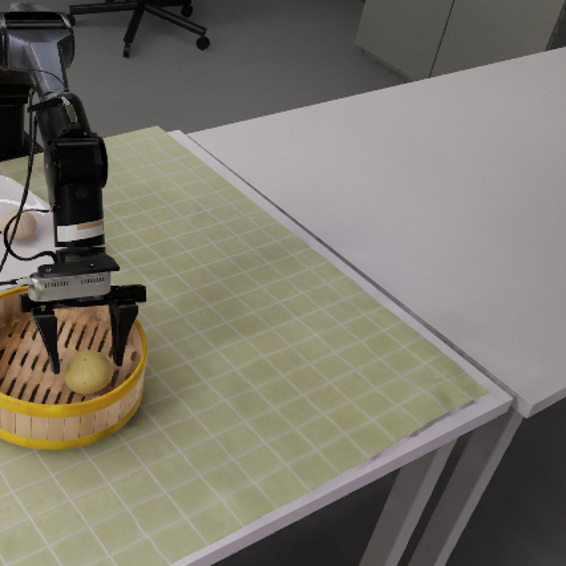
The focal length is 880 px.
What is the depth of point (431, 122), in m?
1.74
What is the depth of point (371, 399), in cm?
109.7
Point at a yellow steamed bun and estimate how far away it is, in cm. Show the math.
Pixel: (79, 372)
Edges: (65, 372), (112, 372)
Apparent size = 112 - 65 = 47 px
Physical size: about 5.4 cm
Depth = focal length * physical size / apparent size = 880 * 5.4 / 47 = 101.1 cm
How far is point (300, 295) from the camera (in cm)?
124.9
